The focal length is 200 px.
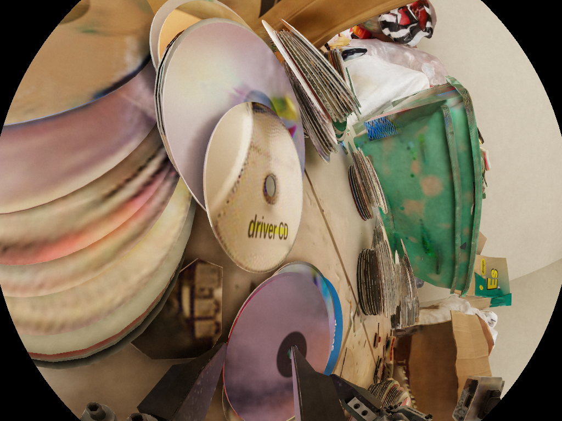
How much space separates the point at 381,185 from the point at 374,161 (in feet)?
0.203

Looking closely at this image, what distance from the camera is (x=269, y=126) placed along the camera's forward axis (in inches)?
3.59

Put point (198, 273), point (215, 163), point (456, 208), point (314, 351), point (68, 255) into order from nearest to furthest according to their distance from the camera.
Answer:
point (68, 255), point (215, 163), point (198, 273), point (314, 351), point (456, 208)

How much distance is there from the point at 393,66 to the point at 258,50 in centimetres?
82.4

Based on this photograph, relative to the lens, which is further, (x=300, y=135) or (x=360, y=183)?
(x=360, y=183)

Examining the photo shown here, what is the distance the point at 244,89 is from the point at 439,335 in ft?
2.130

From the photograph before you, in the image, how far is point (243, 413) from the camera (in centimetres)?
7.2

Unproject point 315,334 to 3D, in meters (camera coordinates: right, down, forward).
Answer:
(0.029, 0.104, 0.144)

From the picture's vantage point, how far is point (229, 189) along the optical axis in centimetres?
6.7

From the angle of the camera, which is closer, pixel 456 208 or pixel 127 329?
pixel 127 329

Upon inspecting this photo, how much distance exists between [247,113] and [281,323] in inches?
4.86

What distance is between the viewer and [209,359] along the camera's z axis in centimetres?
6.1

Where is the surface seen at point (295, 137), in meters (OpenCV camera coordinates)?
(0.010, -0.052, 0.137)

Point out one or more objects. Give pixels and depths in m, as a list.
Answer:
- small white disc (256, 148): 0.082 m

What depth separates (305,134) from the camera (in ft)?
0.750

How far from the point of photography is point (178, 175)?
0.228 feet

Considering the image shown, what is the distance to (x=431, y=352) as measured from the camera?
1.043ft

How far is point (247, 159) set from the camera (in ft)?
0.250
